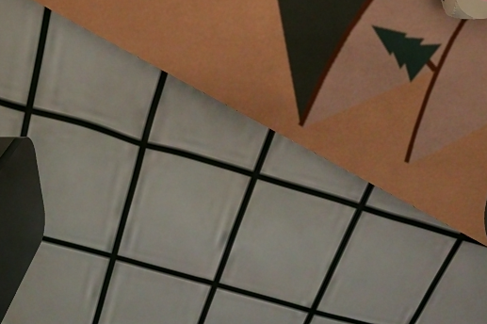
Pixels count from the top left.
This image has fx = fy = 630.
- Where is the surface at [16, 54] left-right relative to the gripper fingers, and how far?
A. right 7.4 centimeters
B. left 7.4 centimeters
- B
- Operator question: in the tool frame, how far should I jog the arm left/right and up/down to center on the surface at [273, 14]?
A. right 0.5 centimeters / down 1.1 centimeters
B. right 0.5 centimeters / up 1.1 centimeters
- B
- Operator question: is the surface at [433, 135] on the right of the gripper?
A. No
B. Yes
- B
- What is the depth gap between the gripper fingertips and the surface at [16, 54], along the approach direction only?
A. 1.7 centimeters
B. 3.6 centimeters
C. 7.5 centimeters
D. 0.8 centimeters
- C
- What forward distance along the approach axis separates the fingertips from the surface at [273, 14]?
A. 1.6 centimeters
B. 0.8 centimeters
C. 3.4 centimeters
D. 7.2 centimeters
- D
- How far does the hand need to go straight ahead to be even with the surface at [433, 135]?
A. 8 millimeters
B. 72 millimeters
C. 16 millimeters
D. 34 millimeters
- B
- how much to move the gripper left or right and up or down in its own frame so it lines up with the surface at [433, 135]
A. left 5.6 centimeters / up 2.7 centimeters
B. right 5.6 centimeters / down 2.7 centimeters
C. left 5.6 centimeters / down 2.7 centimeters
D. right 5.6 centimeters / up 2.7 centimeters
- B
